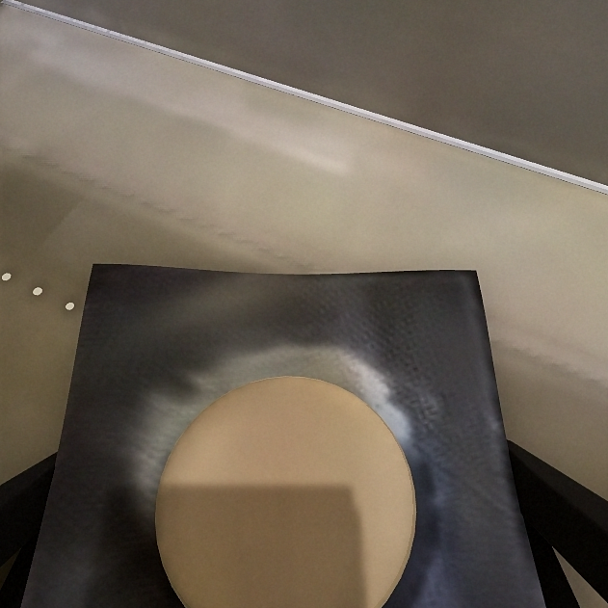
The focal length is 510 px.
Query: Estimate the true distance between pixel (403,422) and pixel (495,562). Tell me briefly.
Result: The distance is about 3.0 cm.
Query: What's the straight distance from pixel (164,532) over to the beige soap bar seen at (242,518)? Tell me briefly.
Result: About 1.4 cm, straight-line.
Query: distance from camera to the beige soap bar seen at (242,518)? Tell me briefly.
Result: The depth is 9.0 cm.
Query: Can you tell how far pixel (297,332) is from the camera? Tell me briefly.
Result: Pixel (297,332) sits about 11.7 cm away.
Query: depth of pixel (378,463)
Tell me briefly.
Result: Looks like 9.6 cm.
Query: Give the depth of pixel (164,532) relative to the camera. Tell me briefly.
Result: It's roughly 8.9 cm from the lens.
Query: how far apart pixel (351,409) and pixel (198,462)
Tell me briefly.
Result: The distance is about 3.1 cm.
Query: Is the gap between the camera and pixel (351,409) smaller than 20 cm?
Result: Yep.
